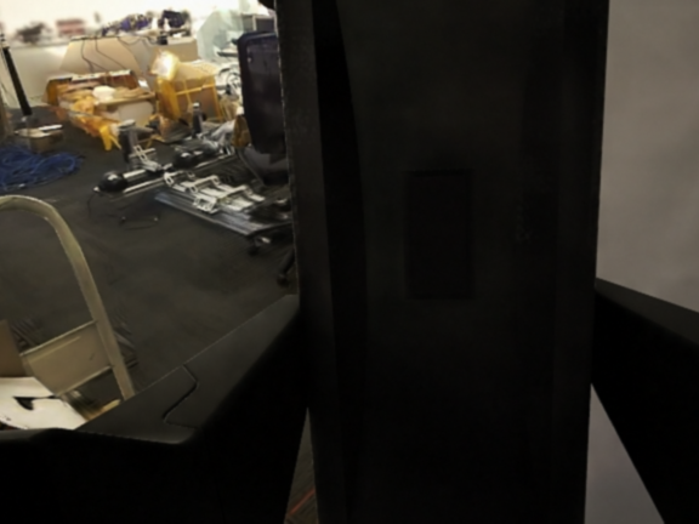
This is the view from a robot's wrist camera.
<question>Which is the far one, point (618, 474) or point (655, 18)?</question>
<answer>I think point (618, 474).</answer>
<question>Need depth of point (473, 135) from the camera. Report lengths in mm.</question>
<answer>I'd say 83 millimetres.</answer>
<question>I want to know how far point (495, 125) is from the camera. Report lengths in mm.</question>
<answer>82 millimetres, roughly.</answer>
